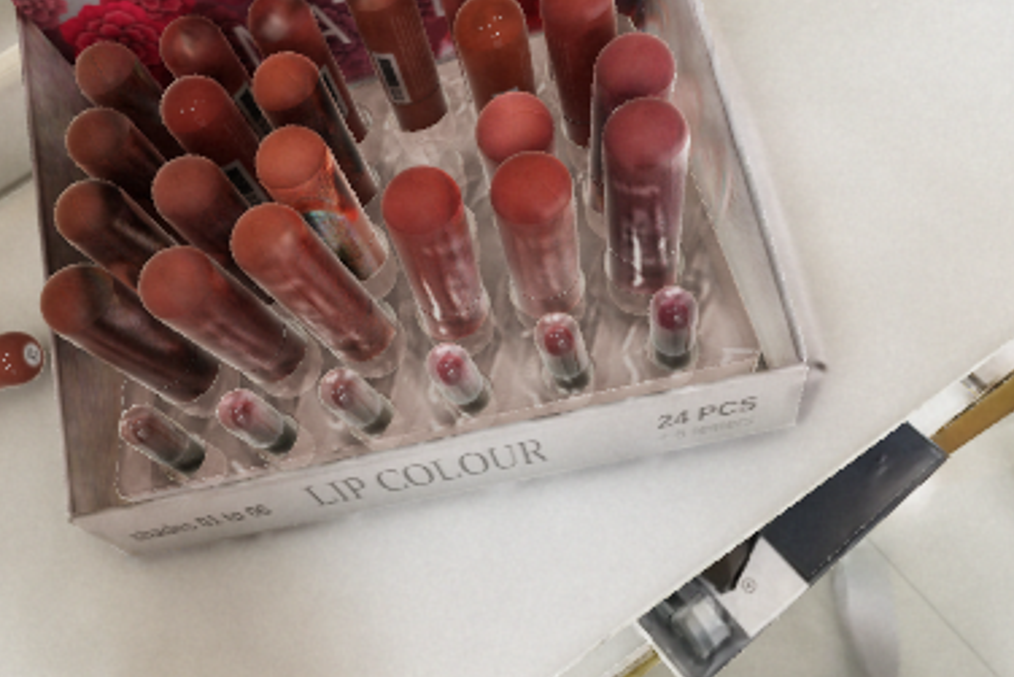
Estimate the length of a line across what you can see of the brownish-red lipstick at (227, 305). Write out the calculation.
Physical size ≈ 2.1 cm
Edges: (201, 344), (242, 284)
Apparent size = √((242 − 201)² + (344 − 284)²) = 73 px
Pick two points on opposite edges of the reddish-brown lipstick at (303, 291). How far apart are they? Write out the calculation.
Physical size ≈ 2.1 cm
Edges: (285, 310), (336, 259)
Apparent size = √((336 − 285)² + (310 − 259)²) = 72 px
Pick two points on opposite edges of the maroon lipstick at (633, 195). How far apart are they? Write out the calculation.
Physical size ≈ 2.1 cm
Edges: (604, 195), (684, 195)
Apparent size = 684 − 604 = 80 px
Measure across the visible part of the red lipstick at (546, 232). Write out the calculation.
Physical size ≈ 2.0 cm
Edges: (499, 237), (576, 230)
Apparent size = √((576 − 499)² + (237 − 230)²) = 77 px
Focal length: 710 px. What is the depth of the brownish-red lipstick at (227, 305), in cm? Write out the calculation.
Distance = focal length × physical size / apparent size = 710 × 2.1 / 73 = 20.4 cm
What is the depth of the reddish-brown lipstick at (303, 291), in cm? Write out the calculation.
Distance = focal length × physical size / apparent size = 710 × 2.1 / 72 = 20.7 cm
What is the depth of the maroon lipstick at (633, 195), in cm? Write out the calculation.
Distance = focal length × physical size / apparent size = 710 × 2.1 / 80 = 18.6 cm
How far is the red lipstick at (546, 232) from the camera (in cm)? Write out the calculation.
Distance = focal length × physical size / apparent size = 710 × 2.0 / 77 = 18.4 cm
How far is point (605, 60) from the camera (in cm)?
18.8
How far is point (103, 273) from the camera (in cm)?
19.6
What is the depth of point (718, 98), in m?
0.202
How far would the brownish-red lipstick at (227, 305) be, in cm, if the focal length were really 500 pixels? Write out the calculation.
Distance = focal length × physical size / apparent size = 500 × 2.1 / 73 = 14.4 cm
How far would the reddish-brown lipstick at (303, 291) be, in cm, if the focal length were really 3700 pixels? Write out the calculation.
Distance = focal length × physical size / apparent size = 3700 × 2.1 / 72 = 107.9 cm
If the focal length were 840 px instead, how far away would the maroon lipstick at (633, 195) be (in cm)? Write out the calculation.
Distance = focal length × physical size / apparent size = 840 × 2.1 / 80 = 22.1 cm
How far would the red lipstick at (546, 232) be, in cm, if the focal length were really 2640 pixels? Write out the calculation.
Distance = focal length × physical size / apparent size = 2640 × 2.0 / 77 = 68.6 cm
